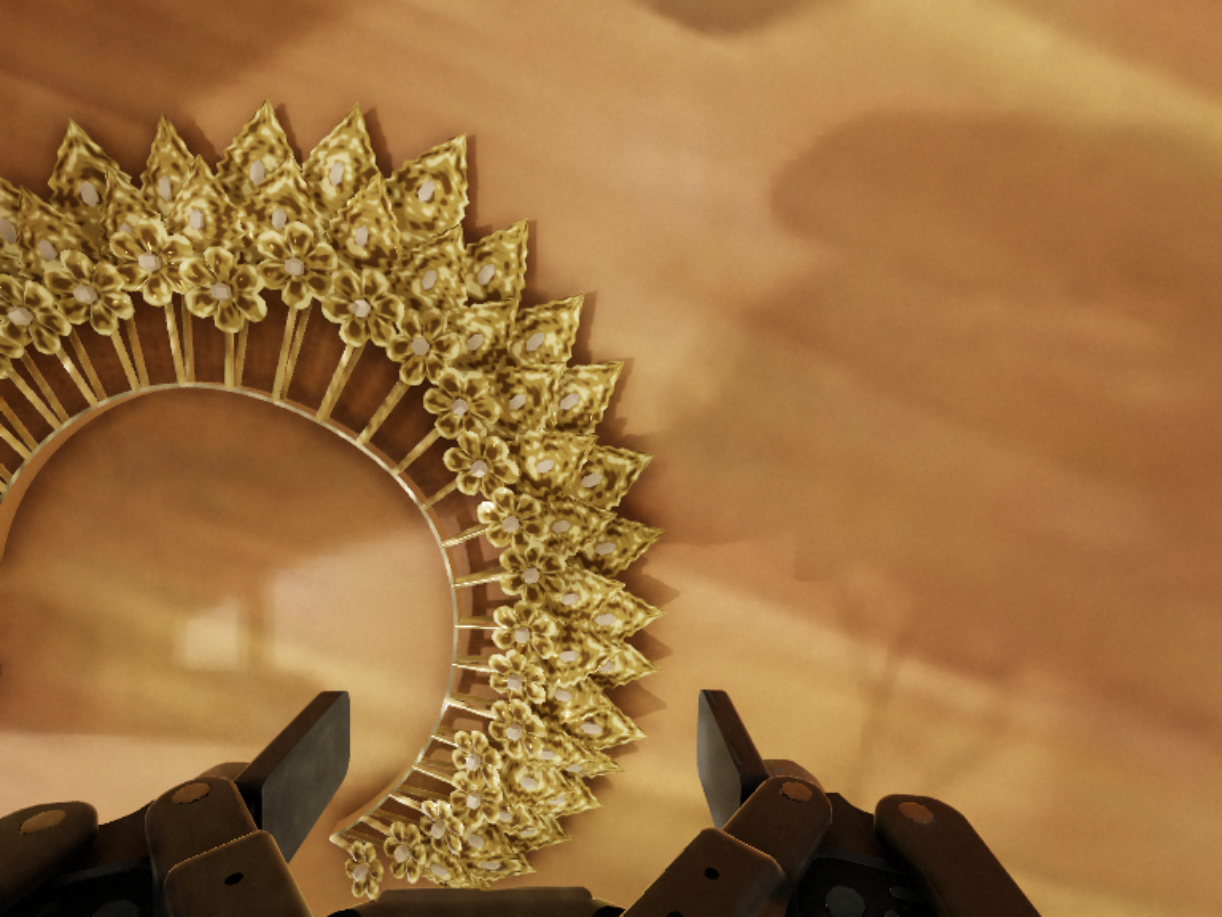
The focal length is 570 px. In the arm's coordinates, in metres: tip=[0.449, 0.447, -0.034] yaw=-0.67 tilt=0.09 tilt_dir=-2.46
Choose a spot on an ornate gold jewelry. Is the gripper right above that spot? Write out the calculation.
Ornate gold jewelry: pixel (565, 615)
Where the gripper would land: (544, 633)
Gap right in the image ≈ 0.007 m
Gap up in the image ≈ 0.003 m
Image right, in the arm's axes = (cos(yaw), sin(yaw)) = (cos(-0.67), sin(-0.67)) = (0.784, -0.621)
Image up, in the arm's axes = (-sin(yaw), cos(yaw)) = (0.621, 0.784)
Move = gap right · image right + gap up · image up = 0.007 · (0.784, -0.621) + 0.003 · (0.621, 0.784) = (0.007, -0.002) m
Target = tip + move = (0.449, 0.447) + (0.007, -0.002) = (0.456, 0.445) m
Length of the move = √(0.007² + (-0.002)²) = 0.007 m
Lined up (within 0.02 m)? 0.007 < 0.02, so yes
